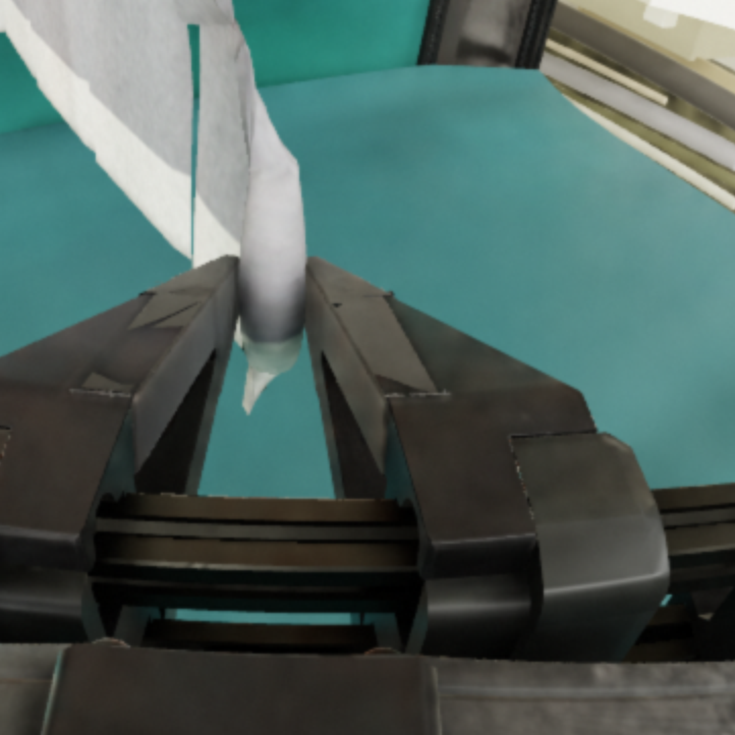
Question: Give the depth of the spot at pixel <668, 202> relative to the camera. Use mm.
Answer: 673 mm

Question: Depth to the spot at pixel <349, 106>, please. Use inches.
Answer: 25.3 in

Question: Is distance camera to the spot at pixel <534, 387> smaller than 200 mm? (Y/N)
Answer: Y

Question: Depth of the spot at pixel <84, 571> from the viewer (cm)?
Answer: 7.7 cm

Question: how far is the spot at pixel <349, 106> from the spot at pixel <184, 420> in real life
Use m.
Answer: 0.557 m

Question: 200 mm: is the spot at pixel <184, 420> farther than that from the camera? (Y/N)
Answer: N

